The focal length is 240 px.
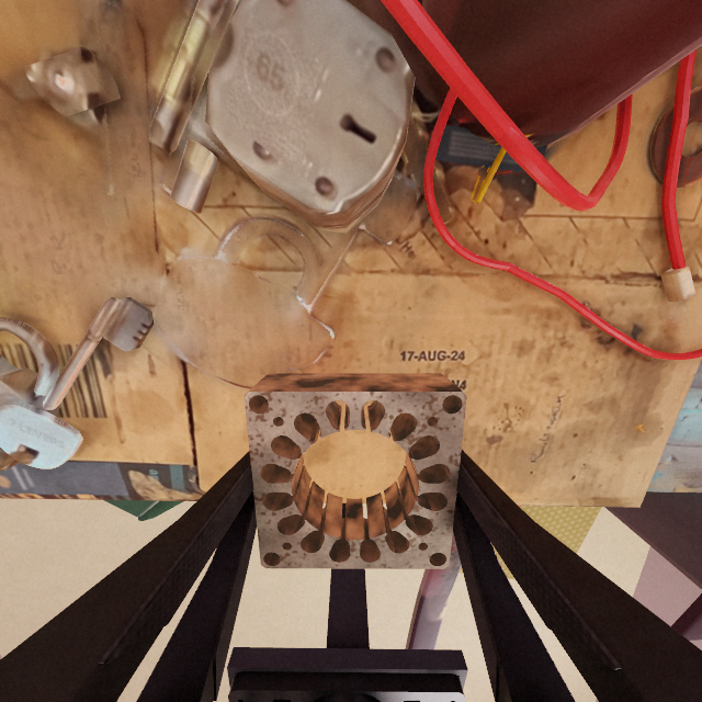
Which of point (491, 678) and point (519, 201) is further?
point (519, 201)

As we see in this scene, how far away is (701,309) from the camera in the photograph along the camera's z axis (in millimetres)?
144

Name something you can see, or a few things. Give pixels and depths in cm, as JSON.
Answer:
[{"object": "dark brown washer", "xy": [660, 147], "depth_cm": 12.1}, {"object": "silver padlock", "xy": [287, 79], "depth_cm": 8.7}, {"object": "red cable", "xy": [676, 281], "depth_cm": 13.3}, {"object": "small metal fitting", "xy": [59, 86], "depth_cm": 10.4}]

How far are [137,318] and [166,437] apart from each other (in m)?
0.082

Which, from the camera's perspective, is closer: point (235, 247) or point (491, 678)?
point (491, 678)

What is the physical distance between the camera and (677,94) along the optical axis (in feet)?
0.372

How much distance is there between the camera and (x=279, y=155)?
92 mm

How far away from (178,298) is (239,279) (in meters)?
0.039

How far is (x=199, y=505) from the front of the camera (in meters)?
0.065

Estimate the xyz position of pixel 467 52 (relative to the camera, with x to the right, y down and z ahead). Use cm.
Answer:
(4.6, -11.7, 9.3)

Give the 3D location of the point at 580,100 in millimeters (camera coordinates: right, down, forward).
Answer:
(88, -96, 91)

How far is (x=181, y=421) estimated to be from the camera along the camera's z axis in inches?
6.29

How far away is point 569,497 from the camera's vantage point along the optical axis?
0.178 metres

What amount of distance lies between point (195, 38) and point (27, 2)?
82mm

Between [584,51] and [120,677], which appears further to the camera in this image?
[584,51]

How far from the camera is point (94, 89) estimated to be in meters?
0.106

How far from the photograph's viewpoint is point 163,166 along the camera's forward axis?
0.403ft

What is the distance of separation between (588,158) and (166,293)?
24.2 centimetres
